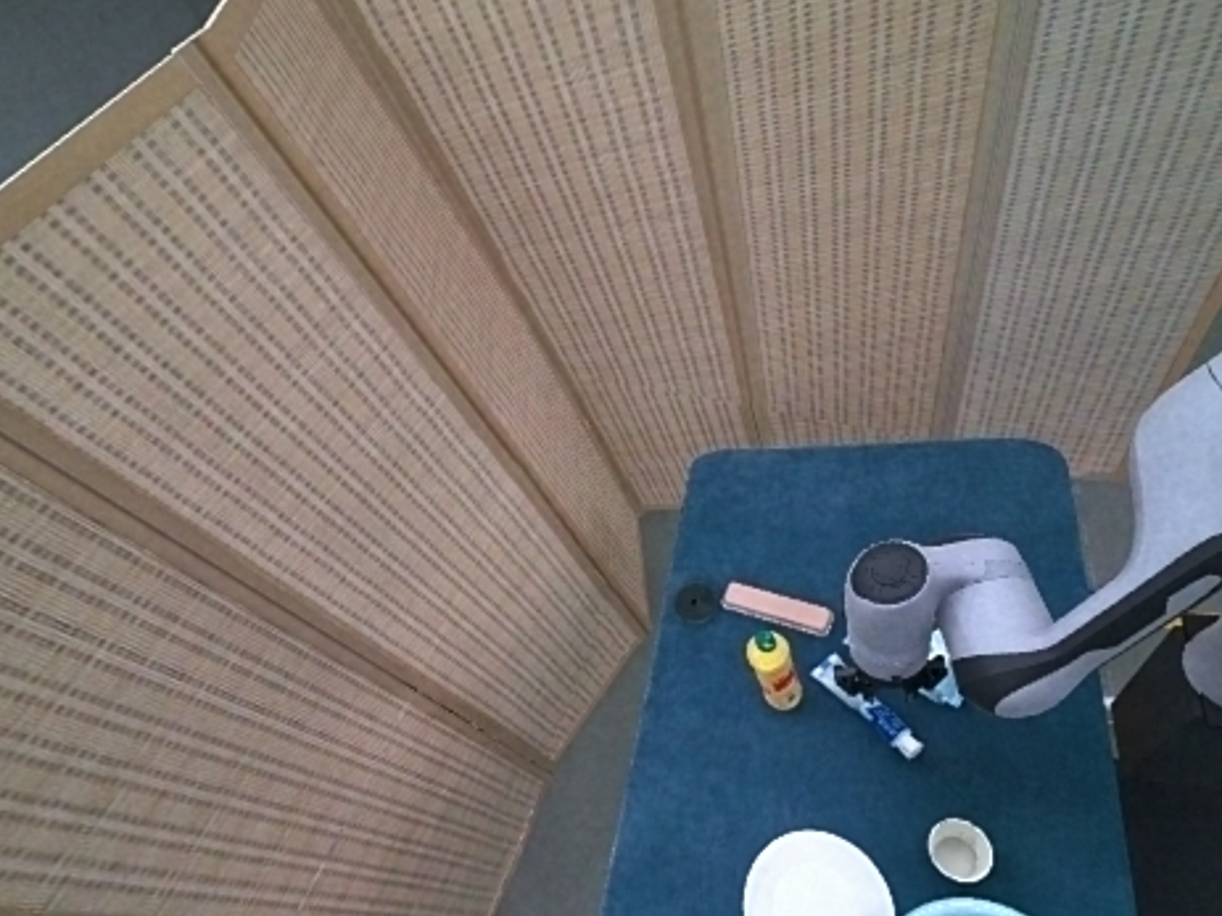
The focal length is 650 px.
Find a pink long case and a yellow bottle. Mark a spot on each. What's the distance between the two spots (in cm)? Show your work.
Pink long case: at (764, 603), depth ≈ 118.9 cm
Yellow bottle: at (779, 679), depth ≈ 98.5 cm
Difference across the image ≈ 10.1 cm
Depth difference = 118.9 − 98.5 = 20.4 cm
Distance = √(difference across the image² + depth difference²) = √(10.1² + 20.4²) = 22.8 cm
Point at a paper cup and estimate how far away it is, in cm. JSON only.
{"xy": [946, 840], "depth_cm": 92.1}
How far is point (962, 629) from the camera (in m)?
0.62
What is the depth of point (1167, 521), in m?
0.48
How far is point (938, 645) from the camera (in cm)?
100.2
